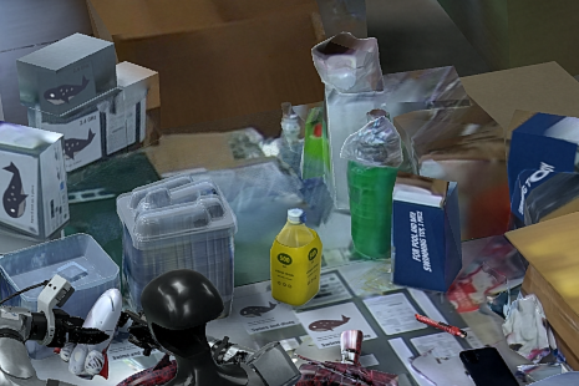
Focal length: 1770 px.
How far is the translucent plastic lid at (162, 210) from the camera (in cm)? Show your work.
True span ≈ 21.4 cm
Opposite edges: (120, 217), (226, 200)
Apparent span = √((226 − 120)² + (217 − 200)²) = 107 px
Distance = focal length × true span / apparent span = 1770 × 21.4 / 107 = 354.0 cm
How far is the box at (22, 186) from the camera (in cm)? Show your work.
True span ≈ 24.3 cm
Opposite edges: (18, 124), (26, 240)
Apparent span = √((26 − 18)² + (240 − 124)²) = 116 px
Distance = focal length × true span / apparent span = 1770 × 24.3 / 116 = 370.8 cm
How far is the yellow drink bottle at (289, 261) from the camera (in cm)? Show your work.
True span ≈ 10.8 cm
Opposite edges: (270, 260), (321, 264)
Apparent span = √((321 − 270)² + (264 − 260)²) = 51 px
Distance = focal length × true span / apparent span = 1770 × 10.8 / 51 = 374.8 cm
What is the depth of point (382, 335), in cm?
349.7
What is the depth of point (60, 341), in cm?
302.3
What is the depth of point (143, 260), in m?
3.44
